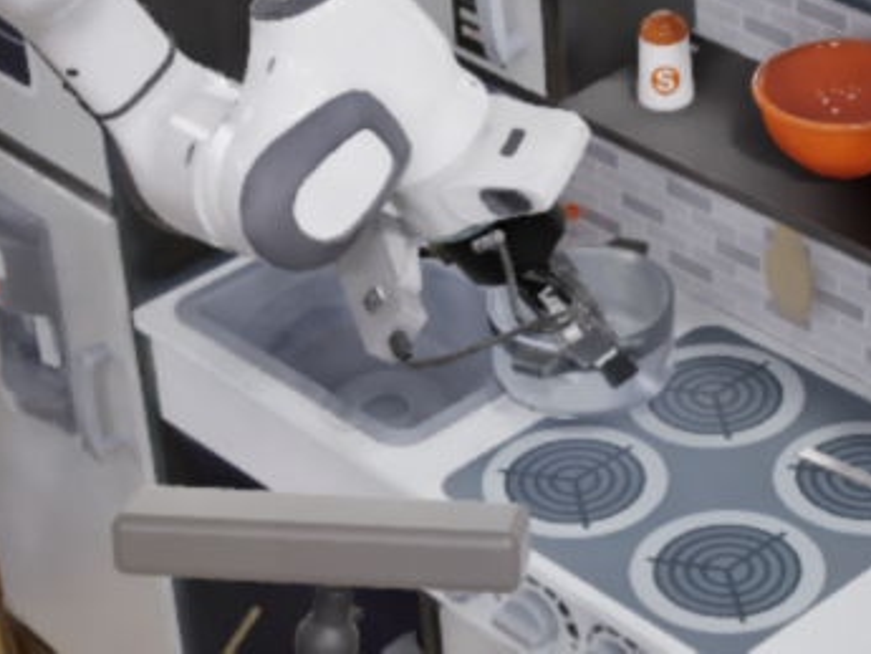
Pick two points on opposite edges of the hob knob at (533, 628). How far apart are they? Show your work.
Physical size ~ 4.1 cm
Edge pixels: (506, 601), (551, 646)
Apparent size = sqrt((551 - 506)**2 + (646 - 601)**2) = 64 px
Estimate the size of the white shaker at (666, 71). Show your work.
Physical size ~ 6.3 cm
Edge pixels: (666, 10), (666, 111)
Apparent size = 111 - 10 = 101 px
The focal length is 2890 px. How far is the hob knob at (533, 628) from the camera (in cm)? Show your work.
Distance from the camera = focal length * physical size / apparent size = 2890 * 4.1 / 64 = 185.1 cm
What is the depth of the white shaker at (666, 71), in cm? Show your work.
Distance from the camera = focal length * physical size / apparent size = 2890 * 6.3 / 101 = 180.3 cm
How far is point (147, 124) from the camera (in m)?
1.694
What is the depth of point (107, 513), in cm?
220.8
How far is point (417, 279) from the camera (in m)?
1.712
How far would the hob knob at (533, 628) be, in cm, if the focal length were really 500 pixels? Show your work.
Distance from the camera = focal length * physical size / apparent size = 500 * 4.1 / 64 = 32.0 cm
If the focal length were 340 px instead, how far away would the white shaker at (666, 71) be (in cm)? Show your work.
Distance from the camera = focal length * physical size / apparent size = 340 * 6.3 / 101 = 21.2 cm
